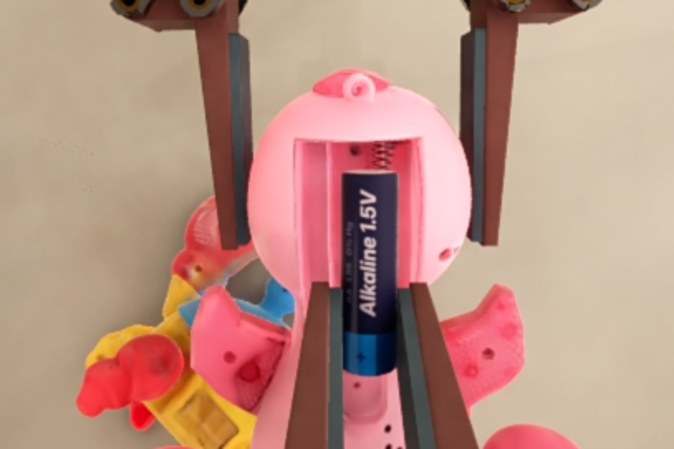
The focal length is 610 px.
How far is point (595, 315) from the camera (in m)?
0.347
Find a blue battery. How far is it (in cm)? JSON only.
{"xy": [366, 259], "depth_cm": 14.3}
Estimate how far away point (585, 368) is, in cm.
34.3
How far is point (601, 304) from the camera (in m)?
0.348
